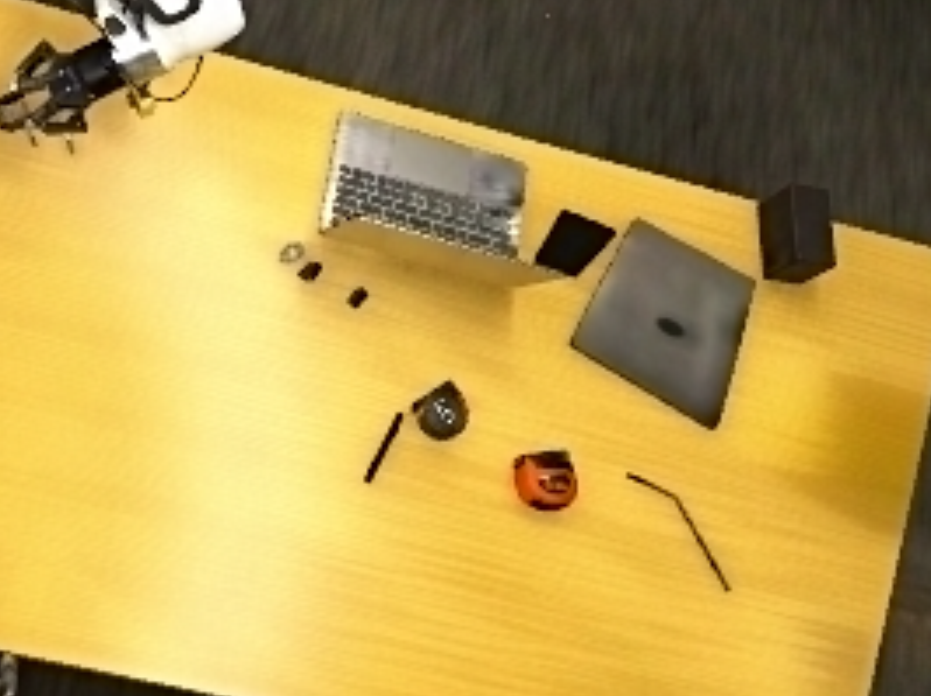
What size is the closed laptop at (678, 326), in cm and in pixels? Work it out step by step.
Physical size ≈ 24.3 cm
Opposite edges: (598, 283), (737, 357)
Apparent size = √((737 - 598)² + (357 - 283)²) = 157 px
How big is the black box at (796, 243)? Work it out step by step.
Physical size ≈ 15.9 cm
Opposite edges: (792, 181), (800, 283)
Apparent size = √((800 - 792)² + (283 - 181)²) = 102 px
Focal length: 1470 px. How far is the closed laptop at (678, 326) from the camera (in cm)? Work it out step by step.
Distance = focal length · physical size / apparent size = 1470 · 24.3 / 157 = 227.5 cm
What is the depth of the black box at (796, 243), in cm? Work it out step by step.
Distance = focal length · physical size / apparent size = 1470 · 15.9 / 102 = 229.1 cm
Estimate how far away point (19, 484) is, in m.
1.88
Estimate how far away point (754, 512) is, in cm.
215.1
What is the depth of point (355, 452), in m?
2.02
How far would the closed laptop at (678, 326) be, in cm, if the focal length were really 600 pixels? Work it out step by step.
Distance = focal length · physical size / apparent size = 600 · 24.3 / 157 = 92.9 cm
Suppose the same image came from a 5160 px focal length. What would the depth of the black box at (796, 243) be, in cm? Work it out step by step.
Distance = focal length · physical size / apparent size = 5160 · 15.9 / 102 = 804.4 cm
